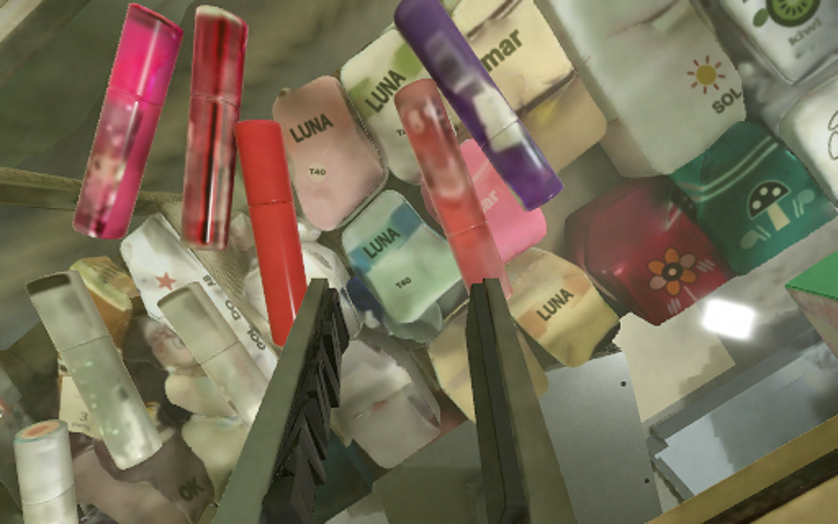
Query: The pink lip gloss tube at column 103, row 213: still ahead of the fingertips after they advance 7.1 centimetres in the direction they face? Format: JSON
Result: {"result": false}
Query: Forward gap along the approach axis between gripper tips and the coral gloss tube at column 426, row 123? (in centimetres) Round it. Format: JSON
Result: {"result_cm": 7}
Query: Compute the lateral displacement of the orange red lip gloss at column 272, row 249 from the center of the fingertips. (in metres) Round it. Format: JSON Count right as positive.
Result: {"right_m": -0.05}
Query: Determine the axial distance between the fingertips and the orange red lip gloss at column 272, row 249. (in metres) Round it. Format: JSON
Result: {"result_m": 0.04}
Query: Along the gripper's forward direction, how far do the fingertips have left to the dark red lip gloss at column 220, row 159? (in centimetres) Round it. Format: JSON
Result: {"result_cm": 6}
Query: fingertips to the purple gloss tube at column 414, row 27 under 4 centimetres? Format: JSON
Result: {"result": false}
